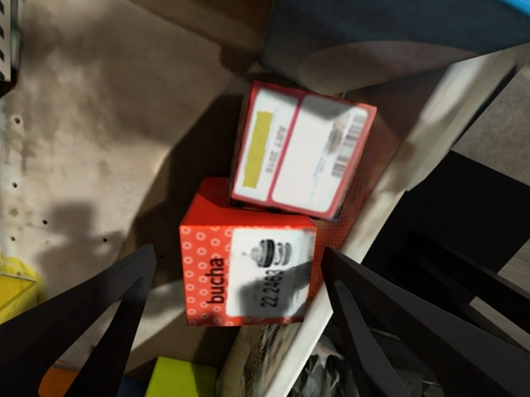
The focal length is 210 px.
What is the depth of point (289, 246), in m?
0.093
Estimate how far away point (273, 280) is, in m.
0.098
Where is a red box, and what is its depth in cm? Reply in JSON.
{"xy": [247, 253], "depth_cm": 9.3}
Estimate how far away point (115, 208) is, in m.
0.194
